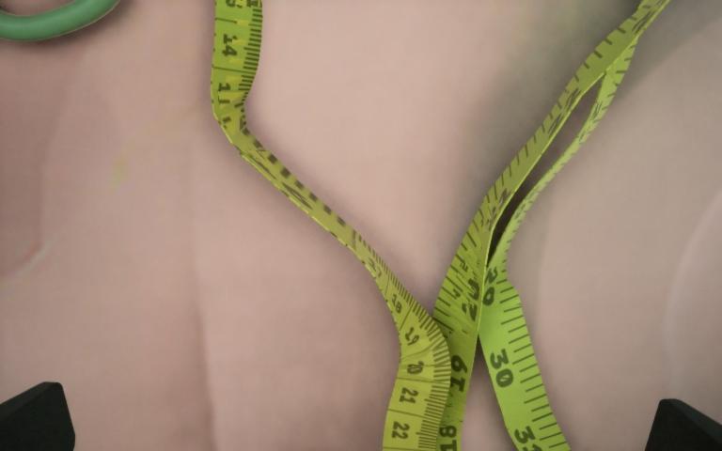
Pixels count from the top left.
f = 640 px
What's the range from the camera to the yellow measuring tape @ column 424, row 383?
16.7 cm
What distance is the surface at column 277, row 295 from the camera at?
17.0 cm
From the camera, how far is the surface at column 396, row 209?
16.3 cm
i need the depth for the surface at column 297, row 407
18.3 cm
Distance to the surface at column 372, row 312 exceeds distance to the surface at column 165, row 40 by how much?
2.9 cm
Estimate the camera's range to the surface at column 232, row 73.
14.2 cm
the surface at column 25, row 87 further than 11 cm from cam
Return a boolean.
True
